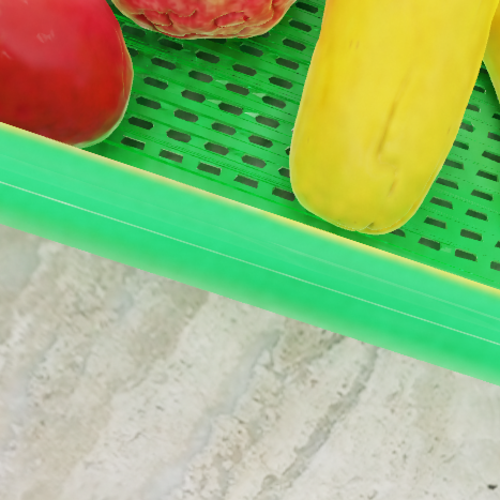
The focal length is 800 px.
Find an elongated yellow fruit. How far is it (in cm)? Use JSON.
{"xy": [421, 51], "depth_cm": 19.4}
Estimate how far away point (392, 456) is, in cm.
23.9
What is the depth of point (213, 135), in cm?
24.2
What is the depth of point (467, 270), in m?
0.25
